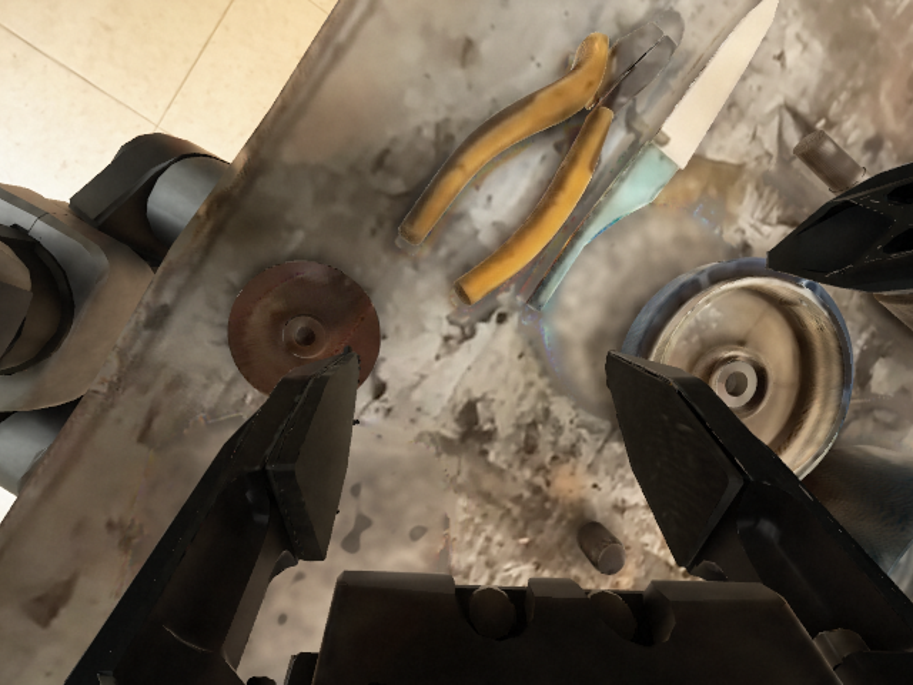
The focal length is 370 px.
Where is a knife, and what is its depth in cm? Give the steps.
Location: (679, 150)
Edge pixels: (641, 144), (675, 171)
Span in the image = √((675 − 641)² + (171 − 144)²) = 43 px
True span ≈ 1.9 cm
Distance = focal length × true span ÷ span in the image = 370 × 1.9 ÷ 43 = 16.3 cm
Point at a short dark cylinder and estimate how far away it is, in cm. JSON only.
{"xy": [595, 548], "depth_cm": 16.9}
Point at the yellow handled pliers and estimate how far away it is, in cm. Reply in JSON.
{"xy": [587, 72], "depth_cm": 14.5}
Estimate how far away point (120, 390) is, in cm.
14.7
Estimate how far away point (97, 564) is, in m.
0.15
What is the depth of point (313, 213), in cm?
15.1
